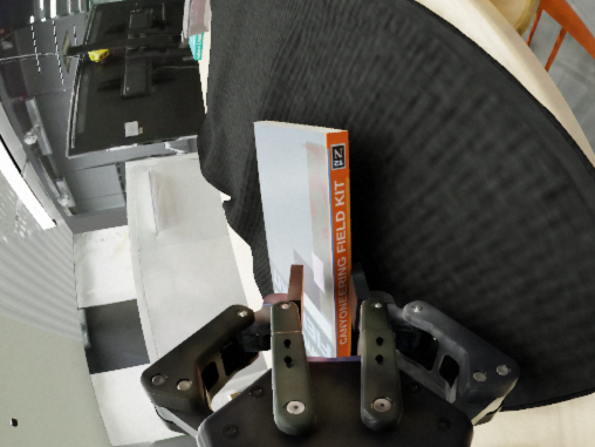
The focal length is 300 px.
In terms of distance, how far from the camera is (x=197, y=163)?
1.83 meters

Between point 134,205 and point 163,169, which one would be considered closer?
point 134,205

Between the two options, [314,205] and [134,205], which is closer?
[314,205]

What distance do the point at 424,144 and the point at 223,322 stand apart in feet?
0.38

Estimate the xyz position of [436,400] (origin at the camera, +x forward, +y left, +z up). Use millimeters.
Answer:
(77, -43, -57)

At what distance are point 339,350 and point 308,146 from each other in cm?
12.8

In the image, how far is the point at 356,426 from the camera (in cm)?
7.2

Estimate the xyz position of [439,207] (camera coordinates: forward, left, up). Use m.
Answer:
(0.122, -0.063, 0.007)

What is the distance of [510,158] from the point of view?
0.292 ft

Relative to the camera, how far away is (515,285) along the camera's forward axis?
93 mm

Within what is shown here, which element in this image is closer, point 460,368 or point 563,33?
point 460,368

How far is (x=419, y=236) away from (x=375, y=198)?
0.116ft

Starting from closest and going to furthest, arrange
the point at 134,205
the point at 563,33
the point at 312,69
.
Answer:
the point at 312,69 → the point at 563,33 → the point at 134,205

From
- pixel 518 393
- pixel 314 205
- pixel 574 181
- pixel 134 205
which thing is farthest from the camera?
pixel 134 205

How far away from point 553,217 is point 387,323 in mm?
76

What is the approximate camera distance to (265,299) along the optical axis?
142mm

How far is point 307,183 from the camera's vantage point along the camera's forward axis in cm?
16.2

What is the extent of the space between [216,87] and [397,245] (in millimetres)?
398

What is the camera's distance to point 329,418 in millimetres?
76

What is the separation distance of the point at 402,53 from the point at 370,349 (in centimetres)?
13.2

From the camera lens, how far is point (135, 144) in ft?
4.86

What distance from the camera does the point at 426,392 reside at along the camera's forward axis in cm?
8.1

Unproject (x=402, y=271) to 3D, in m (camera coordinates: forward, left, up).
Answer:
(0.150, -0.055, -0.026)
